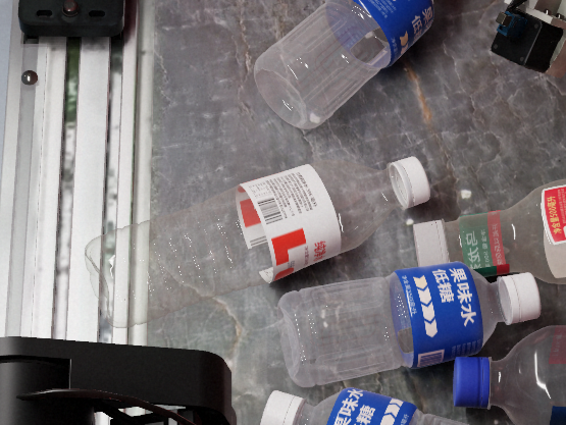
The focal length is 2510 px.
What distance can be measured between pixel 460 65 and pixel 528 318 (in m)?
0.22

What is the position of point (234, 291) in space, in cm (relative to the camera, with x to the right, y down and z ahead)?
(-3.1, 5.1, 161.4)

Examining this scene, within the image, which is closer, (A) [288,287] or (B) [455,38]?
(A) [288,287]

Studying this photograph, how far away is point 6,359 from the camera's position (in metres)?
1.11

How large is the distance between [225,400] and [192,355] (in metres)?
0.03

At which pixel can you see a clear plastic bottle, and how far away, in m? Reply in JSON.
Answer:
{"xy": [394, 14], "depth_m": 1.661}

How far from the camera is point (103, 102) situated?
1.69 m

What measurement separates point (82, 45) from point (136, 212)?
0.14m

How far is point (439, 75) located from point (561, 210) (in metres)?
0.17

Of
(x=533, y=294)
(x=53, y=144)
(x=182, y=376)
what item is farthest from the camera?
(x=53, y=144)

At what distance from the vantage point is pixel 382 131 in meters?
1.68

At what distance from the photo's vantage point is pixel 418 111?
5.545 feet

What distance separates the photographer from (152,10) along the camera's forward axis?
1.74 metres

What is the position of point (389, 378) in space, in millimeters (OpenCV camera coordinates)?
(67, 105, 1582)

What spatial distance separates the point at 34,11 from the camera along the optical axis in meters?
1.70

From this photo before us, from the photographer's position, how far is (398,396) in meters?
1.57

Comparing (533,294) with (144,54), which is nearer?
(533,294)

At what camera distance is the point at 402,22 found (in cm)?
166.5
